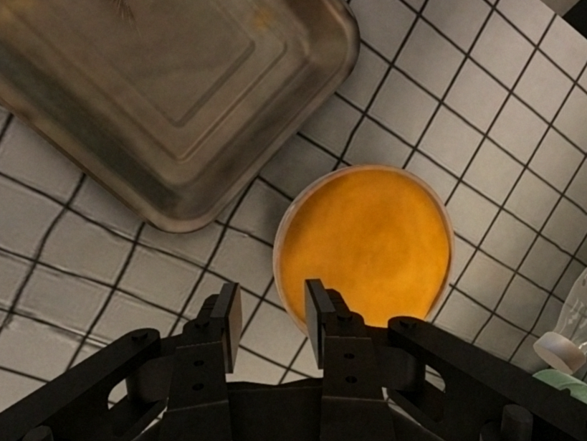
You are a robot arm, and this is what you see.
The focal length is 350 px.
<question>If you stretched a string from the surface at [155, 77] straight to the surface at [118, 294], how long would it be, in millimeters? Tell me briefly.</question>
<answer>Just about 142 mm.</answer>
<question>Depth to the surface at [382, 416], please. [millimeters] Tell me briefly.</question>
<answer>The surface at [382, 416] sits about 61 mm away.</answer>
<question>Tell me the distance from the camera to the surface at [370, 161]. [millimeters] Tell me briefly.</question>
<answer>Its depth is about 263 mm.</answer>
